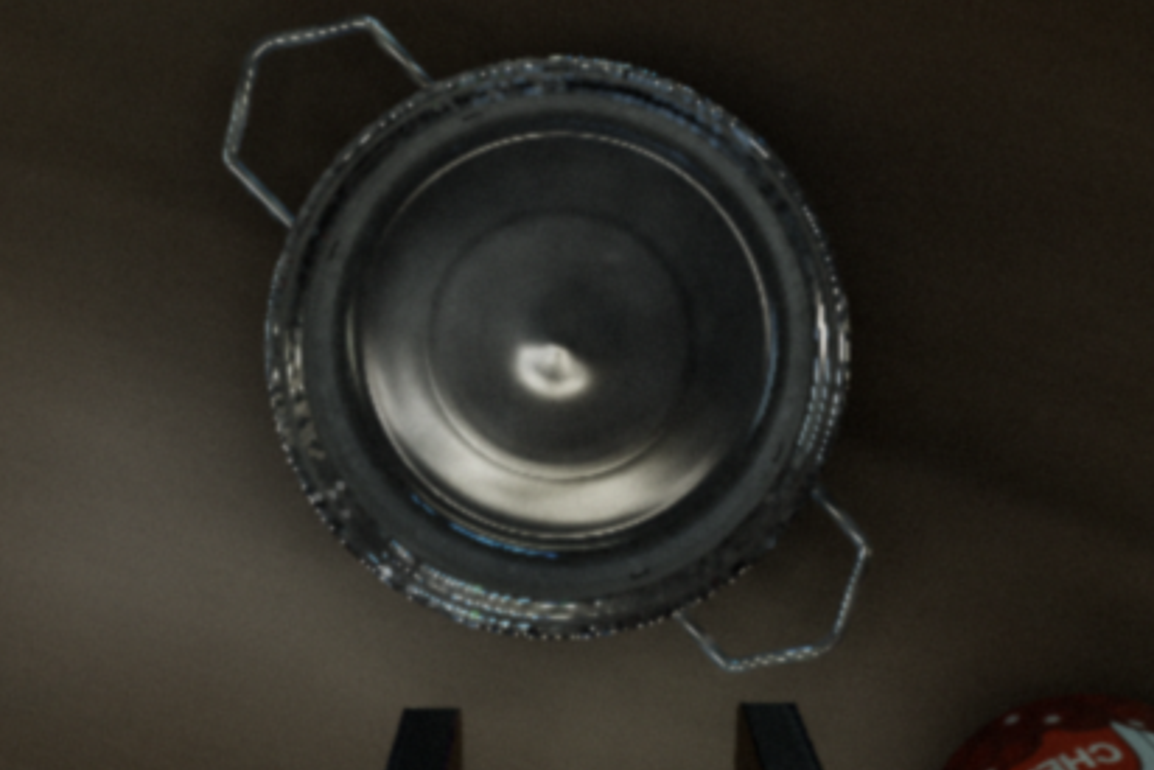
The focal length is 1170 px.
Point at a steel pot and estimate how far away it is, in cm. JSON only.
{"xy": [463, 295], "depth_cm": 22.8}
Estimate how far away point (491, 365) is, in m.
0.23
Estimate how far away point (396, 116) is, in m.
0.19
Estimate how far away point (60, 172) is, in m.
0.23
